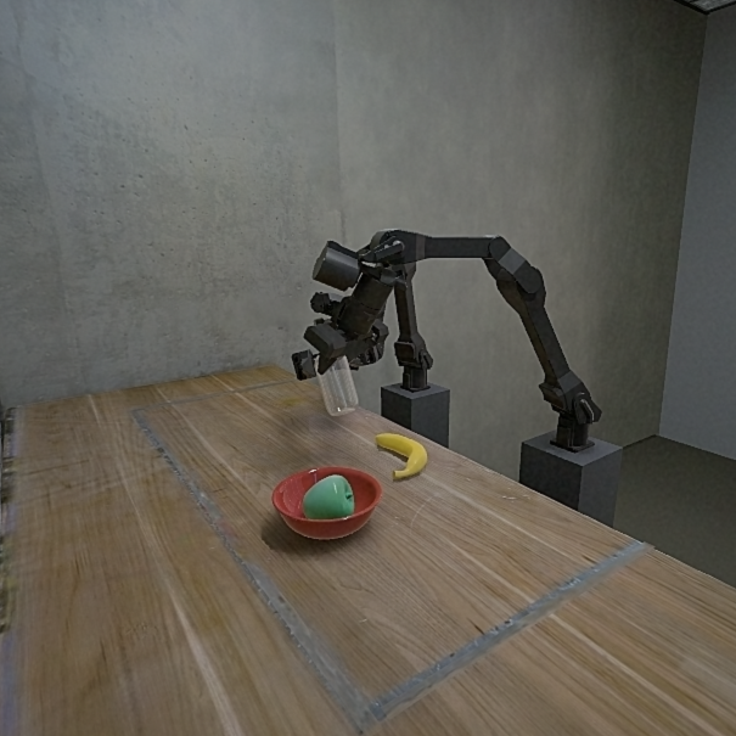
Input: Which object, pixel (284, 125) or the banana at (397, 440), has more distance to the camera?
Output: That's pixel (284, 125).
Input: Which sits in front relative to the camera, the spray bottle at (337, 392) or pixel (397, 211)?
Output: The closer one is the spray bottle at (337, 392).
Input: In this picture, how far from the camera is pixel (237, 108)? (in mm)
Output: Roughly 1486 mm from the viewpoint.
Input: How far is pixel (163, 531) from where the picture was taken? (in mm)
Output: The depth is 737 mm.
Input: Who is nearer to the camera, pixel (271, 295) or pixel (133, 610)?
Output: pixel (133, 610)
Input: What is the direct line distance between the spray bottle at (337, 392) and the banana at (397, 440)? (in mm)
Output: roughly 174 mm
